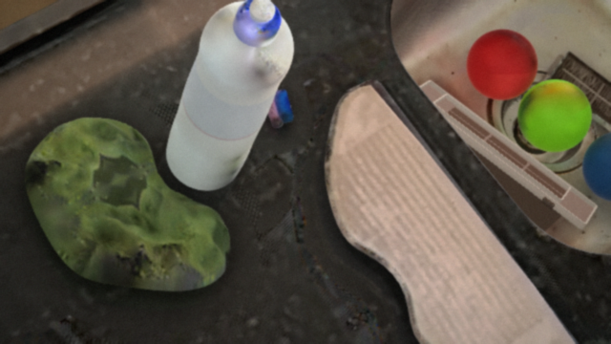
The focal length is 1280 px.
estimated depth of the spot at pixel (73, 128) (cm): 96
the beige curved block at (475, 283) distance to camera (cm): 99
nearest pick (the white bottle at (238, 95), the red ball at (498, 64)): white bottle
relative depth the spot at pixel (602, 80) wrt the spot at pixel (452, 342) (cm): 36
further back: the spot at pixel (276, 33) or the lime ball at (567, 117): lime ball at (567, 117)
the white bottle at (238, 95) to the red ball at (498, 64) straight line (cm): 45
